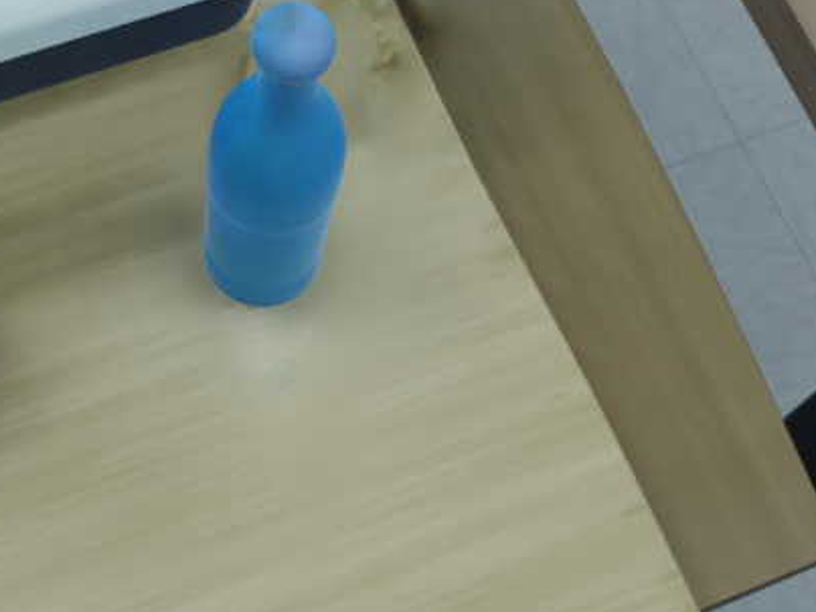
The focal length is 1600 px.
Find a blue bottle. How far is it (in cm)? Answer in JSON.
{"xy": [296, 181], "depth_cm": 34.8}
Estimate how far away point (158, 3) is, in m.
0.357
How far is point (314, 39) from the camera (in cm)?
31.7
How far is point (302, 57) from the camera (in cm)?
31.5
